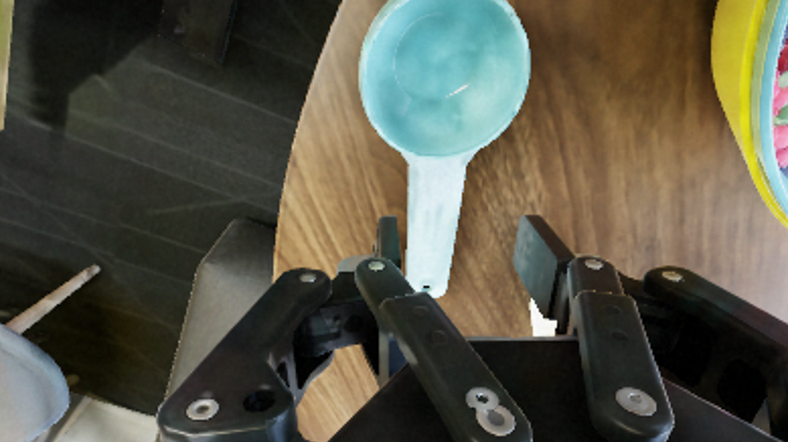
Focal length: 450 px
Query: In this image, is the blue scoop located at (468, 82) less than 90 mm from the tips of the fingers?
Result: Yes.
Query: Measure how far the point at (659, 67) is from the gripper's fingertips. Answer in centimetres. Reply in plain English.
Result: Measured from the fingertips, the point at (659, 67) is 11.7 cm away.
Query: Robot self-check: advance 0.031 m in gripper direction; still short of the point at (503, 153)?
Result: Yes.
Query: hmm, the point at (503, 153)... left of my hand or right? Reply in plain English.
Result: The side of the gripper that the point at (503, 153) is on is the right.
